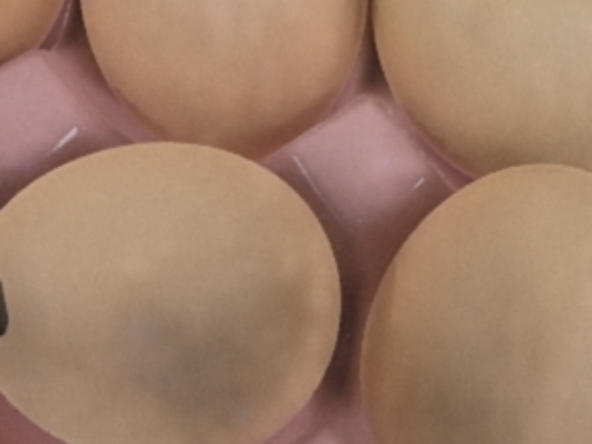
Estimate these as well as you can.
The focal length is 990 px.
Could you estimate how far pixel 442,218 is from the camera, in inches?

Approximately 4.8 inches.

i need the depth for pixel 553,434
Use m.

Estimated at 0.110 meters.

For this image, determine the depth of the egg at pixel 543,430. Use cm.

Approximately 11.0 centimeters.

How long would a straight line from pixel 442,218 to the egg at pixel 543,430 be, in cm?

About 2.8 centimeters.

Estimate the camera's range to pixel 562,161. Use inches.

Pixel 562,161 sits about 5.3 inches away.

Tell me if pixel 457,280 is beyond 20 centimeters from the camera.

no

